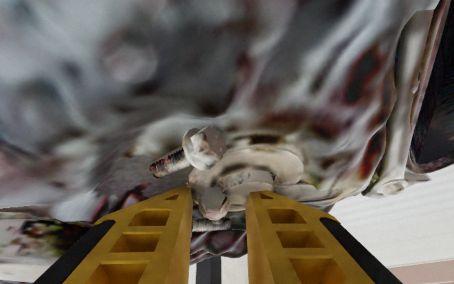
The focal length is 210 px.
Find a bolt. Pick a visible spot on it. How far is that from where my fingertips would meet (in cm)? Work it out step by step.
Where the fingertips would meet: at (219, 192), depth ~ 9.6 cm
Bolt: at (211, 210), depth ~ 8.2 cm
Ahead = object depth - fingertip depth = 8.2 - 9.6 = -1.4 cm
Right of the fingertips ~ -0.3 cm
Down from the fingertips ~ 0.4 cm
Total distance = sqrt(ahead**2 + right**2 + down**2) = sqrt((-1.4)**2 + (-0.3)**2 + 0.4**2) = 1.5 cm
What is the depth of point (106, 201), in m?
0.09
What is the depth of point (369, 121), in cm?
8.0
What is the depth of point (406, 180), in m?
0.13
